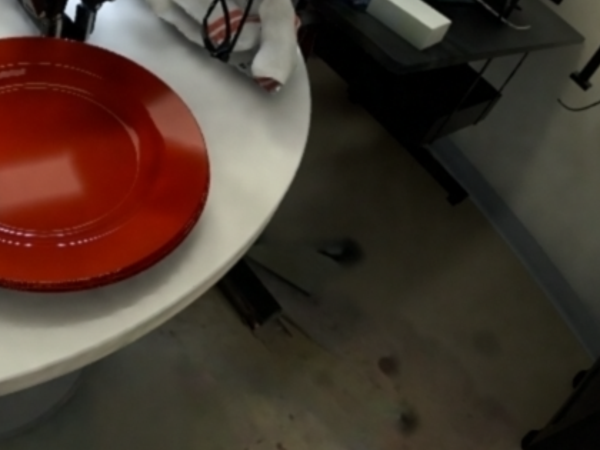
1. Does the spot at pixel x=497, y=66 lie farther from the camera than the spot at pixel x=232, y=15?
Yep.
2. dist the spot at pixel x=540, y=166 to the spot at pixel x=232, y=15? In m, please.
Around 1.49m, point to point.
3. For the spot at pixel x=165, y=426 and the spot at pixel x=297, y=309, which is farther from the camera?
The spot at pixel x=297, y=309, by depth.
